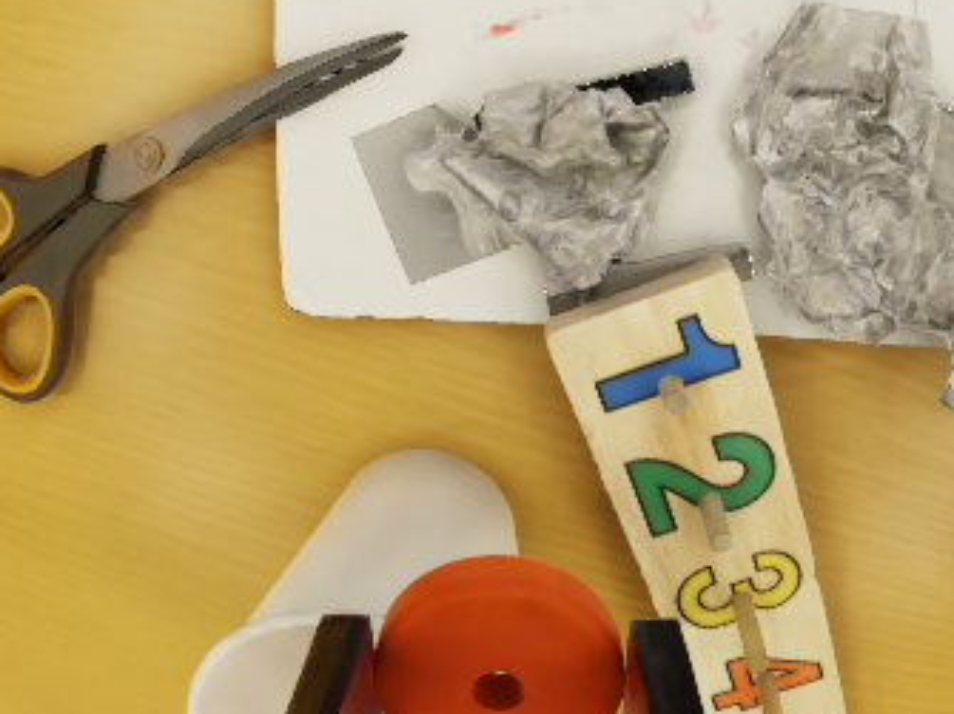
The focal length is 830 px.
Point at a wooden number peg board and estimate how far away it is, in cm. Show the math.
Position in the image: (733, 581)
Edge pixels: (635, 555), (799, 501)
Apparent size = sqrt((799 - 635)**2 + (555 - 501)**2) = 173 px
Physical size ~ 5.3 cm
Depth = focal length * physical size / apparent size = 830 * 5.3 / 173 = 25.4 cm
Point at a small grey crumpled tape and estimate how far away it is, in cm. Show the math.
Position in the image: (545, 192)
Edge pixels: (435, 136), (646, 202)
Apparent size = sqrt((646 - 435)**2 + (202 - 136)**2) = 221 px
Physical size ~ 5.8 cm
Depth = focal length * physical size / apparent size = 830 * 5.8 / 221 = 21.8 cm
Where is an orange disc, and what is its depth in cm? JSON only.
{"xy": [482, 618], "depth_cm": 11.1}
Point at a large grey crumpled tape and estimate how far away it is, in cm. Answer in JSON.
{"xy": [813, 169], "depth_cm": 21.4}
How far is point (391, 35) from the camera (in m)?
0.204
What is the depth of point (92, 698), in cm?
32.0
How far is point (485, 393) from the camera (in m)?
0.257
